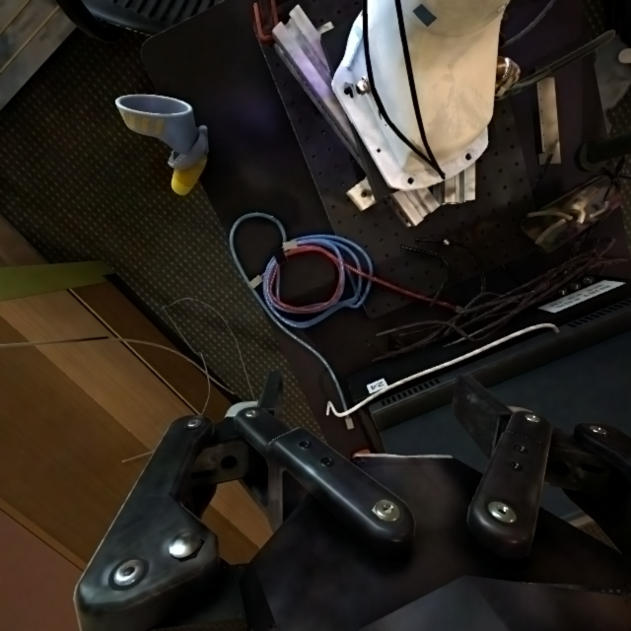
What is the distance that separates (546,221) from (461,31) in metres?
0.35

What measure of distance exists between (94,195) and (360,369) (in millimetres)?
1187

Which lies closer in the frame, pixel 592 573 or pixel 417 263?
pixel 592 573

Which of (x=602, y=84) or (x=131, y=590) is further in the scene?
(x=602, y=84)

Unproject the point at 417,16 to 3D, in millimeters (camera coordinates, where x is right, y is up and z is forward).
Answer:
(81, 238, 245)

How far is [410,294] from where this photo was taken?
0.50m

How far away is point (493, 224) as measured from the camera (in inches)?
19.12

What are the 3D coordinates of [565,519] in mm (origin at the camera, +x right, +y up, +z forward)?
(137, -111, 168)

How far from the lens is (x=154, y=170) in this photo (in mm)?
1111

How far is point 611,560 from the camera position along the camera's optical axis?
0.06 meters

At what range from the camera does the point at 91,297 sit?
0.97 meters

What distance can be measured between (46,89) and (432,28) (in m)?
1.39

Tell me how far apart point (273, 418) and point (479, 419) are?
8.9cm

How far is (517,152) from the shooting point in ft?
1.52

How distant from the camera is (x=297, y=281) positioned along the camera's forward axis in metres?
0.51

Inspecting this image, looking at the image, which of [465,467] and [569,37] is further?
[569,37]

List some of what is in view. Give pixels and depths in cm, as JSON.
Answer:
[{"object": "yellow handled ring", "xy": [159, 110], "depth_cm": 42.3}]

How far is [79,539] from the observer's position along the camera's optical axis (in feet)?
1.76
